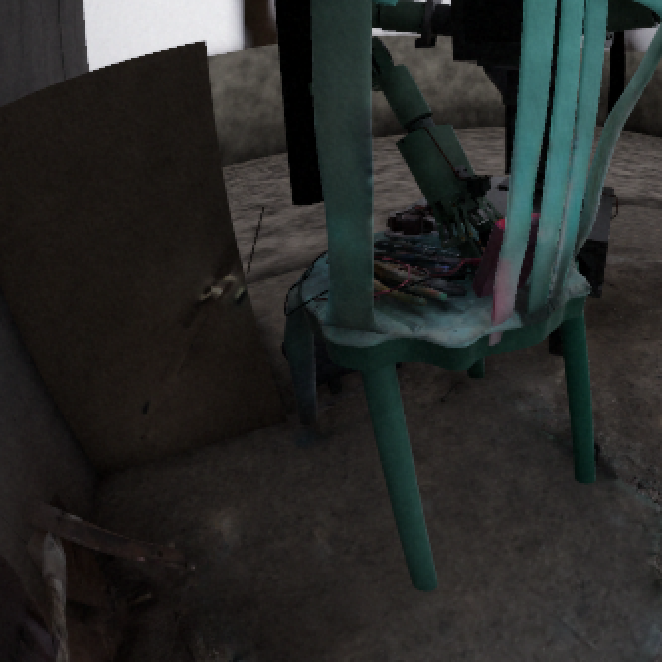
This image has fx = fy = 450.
> When you look at this photo, can you tell me which of the two, the point at (88, 533) or the point at (313, 563), is positioned farther away from the camera that took it? Answer in a sentence.
Ranking the point at (88, 533) and the point at (313, 563) by depth, the farther comes out as the point at (313, 563).
> What's the distance to the point at (585, 428) from the camera position? Answer in a sentence.
In this image, the depth of the point at (585, 428) is roughly 26.6 inches.
> Looking at this photo, would you say the point at (110, 567) is nearer to the camera than the point at (476, 346)? Reply YES or NO.
NO
> I want to know how far the point at (18, 521) is from the camera. Answer in a sentence.
Looking through the camera, the point at (18, 521) is about 23.1 inches away.
> From this vantage point, how far off is the point at (603, 589)? Answer in a sentence.
In this image, the depth of the point at (603, 589) is roughly 20.6 inches.
> What's the length of the vector from the point at (476, 346) to the point at (110, 567)? Answer in a sentence.
The segment joining the point at (476, 346) and the point at (110, 567) has a length of 30.7 inches.
> Compute the norm of the vector from the point at (603, 589) to the point at (18, 521). Answer in a sentence.
The point at (603, 589) and the point at (18, 521) are 37.9 inches apart.
